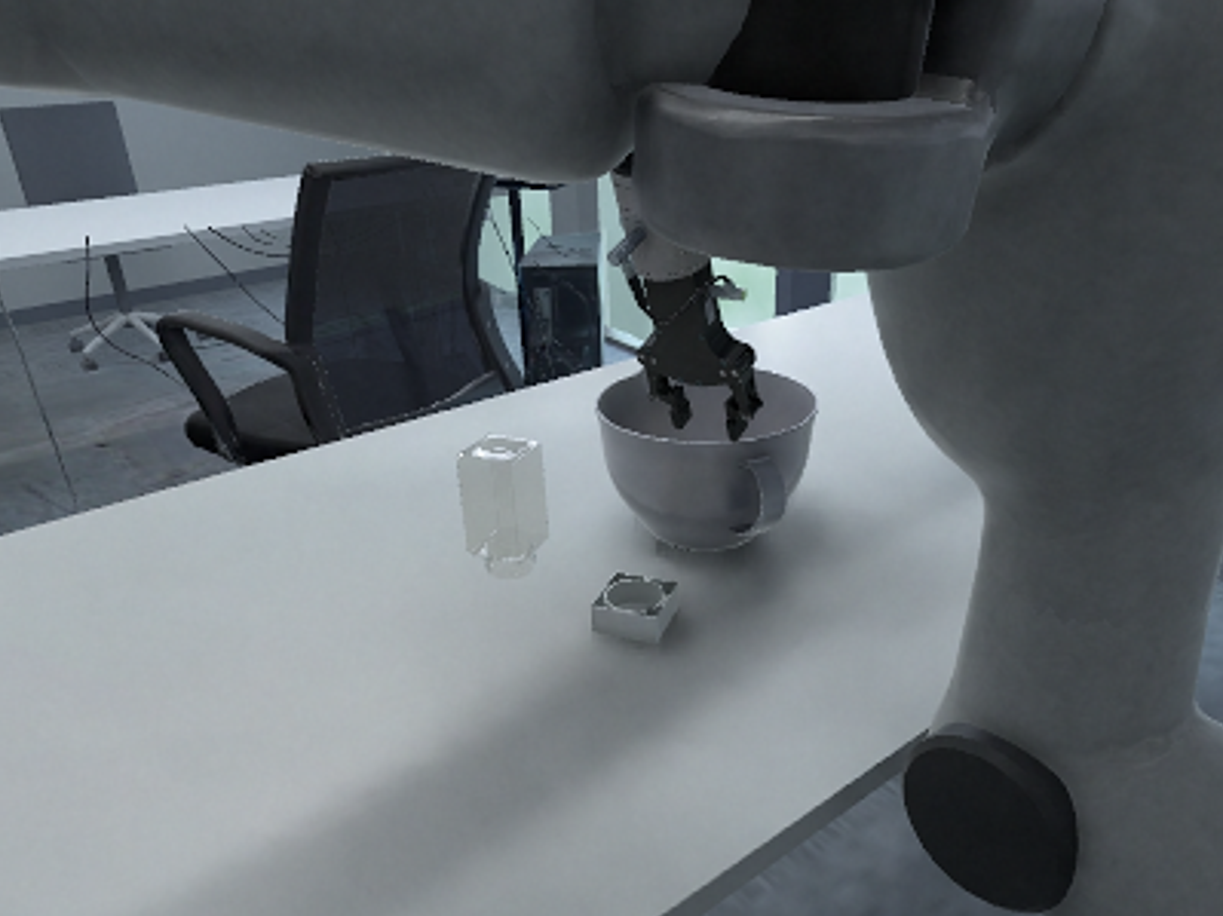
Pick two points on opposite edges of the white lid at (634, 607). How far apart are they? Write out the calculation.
Real span ≈ 6.9 cm
Endpoints: (591, 600), (674, 614)
Span in pixels = √((674 − 591)² + (614 − 600)²) = 84 px
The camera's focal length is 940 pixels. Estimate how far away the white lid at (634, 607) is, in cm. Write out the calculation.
Depth = focal length × real span ÷ span in pixels = 940 × 6.9 ÷ 84 = 77.2 cm
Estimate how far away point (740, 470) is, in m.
0.798
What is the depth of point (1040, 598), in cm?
45.3
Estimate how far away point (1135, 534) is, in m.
0.418
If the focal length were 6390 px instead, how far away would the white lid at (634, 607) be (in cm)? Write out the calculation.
Depth = focal length × real span ÷ span in pixels = 6390 × 6.9 ÷ 84 = 524.9 cm
